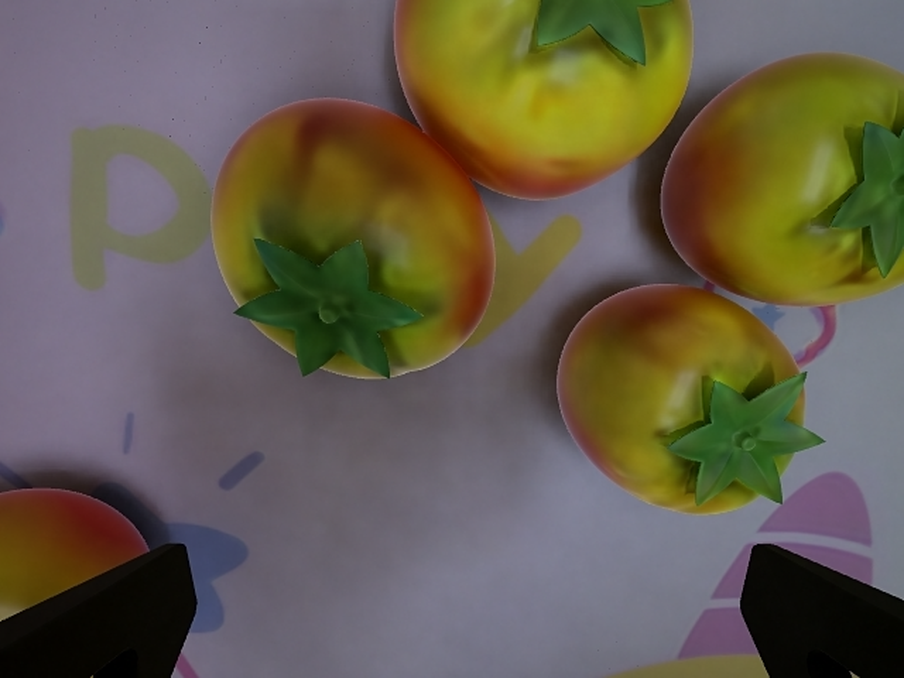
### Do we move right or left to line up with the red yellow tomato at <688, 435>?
right

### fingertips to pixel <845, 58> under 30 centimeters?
yes

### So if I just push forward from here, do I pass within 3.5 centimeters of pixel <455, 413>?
yes

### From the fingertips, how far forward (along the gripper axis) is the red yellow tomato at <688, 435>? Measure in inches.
1.8 inches

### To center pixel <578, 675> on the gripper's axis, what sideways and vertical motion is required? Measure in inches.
2.2 inches to the right and 6.2 inches down

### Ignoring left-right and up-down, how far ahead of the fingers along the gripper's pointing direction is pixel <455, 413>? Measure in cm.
10.1 centimeters

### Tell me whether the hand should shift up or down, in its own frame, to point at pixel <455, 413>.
down

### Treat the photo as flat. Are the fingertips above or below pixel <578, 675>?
above

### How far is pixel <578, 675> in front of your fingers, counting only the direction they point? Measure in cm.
10.2 centimeters

